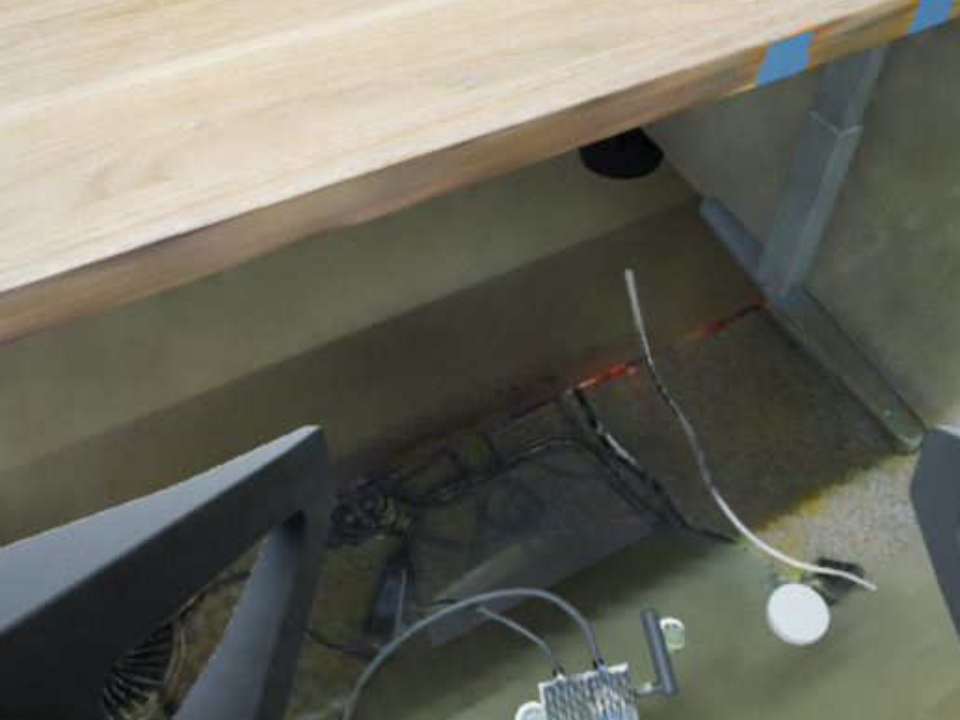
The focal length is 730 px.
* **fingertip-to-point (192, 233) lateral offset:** left by 0.149 metres
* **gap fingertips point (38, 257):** 0.254 metres
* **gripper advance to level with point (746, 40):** 0.289 metres
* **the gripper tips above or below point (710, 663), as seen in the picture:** above
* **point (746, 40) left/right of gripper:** right
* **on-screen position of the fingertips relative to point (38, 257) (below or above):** below
